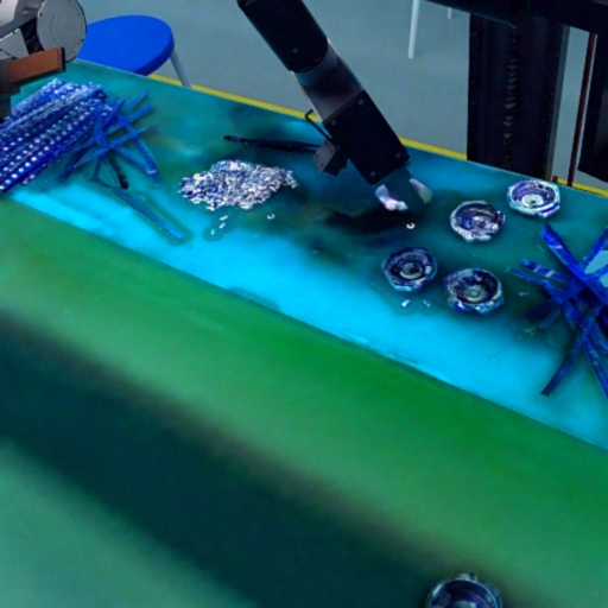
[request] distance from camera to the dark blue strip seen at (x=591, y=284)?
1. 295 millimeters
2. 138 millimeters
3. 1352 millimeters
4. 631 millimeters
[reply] 4
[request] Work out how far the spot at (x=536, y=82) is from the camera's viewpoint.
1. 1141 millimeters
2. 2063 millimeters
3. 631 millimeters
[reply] 1
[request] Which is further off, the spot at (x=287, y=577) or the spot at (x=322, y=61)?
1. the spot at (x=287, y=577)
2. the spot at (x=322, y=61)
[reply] 2
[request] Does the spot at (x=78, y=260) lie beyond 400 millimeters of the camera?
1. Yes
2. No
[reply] 1
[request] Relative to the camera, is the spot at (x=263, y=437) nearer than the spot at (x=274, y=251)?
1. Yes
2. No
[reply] 1
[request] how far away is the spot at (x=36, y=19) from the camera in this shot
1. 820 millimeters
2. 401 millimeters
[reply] 1
